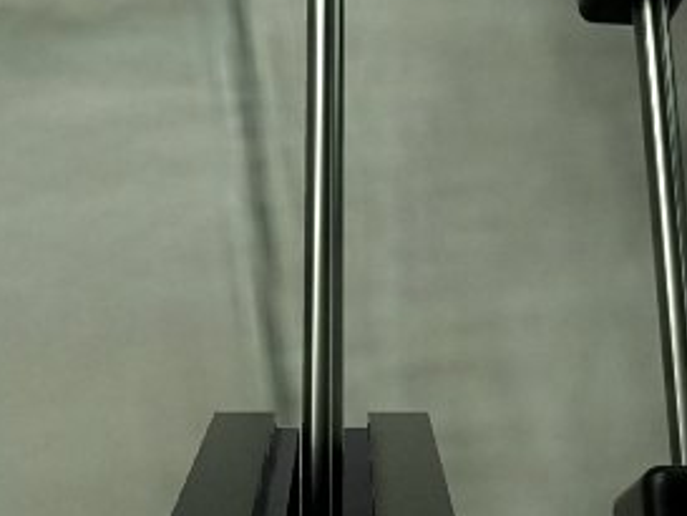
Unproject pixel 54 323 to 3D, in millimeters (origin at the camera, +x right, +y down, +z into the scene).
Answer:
(-33, 7, 176)

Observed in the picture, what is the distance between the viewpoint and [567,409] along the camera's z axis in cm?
17.7

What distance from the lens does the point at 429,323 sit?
180 millimetres

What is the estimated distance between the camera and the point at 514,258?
7.23 inches

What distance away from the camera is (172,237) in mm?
181

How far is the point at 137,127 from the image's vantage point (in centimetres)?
18.6

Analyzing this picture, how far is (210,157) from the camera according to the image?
0.185 meters

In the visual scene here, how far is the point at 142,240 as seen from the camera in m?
0.181

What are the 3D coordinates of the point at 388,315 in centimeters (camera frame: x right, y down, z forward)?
(0.5, 0.7, 18.0)

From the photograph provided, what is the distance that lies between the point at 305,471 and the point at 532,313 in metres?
0.059

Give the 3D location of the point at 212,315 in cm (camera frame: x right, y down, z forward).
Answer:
(-1.5, 0.7, 17.8)

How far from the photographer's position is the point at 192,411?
0.174 meters

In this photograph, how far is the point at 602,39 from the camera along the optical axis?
0.196 metres

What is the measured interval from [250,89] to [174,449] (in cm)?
4.6
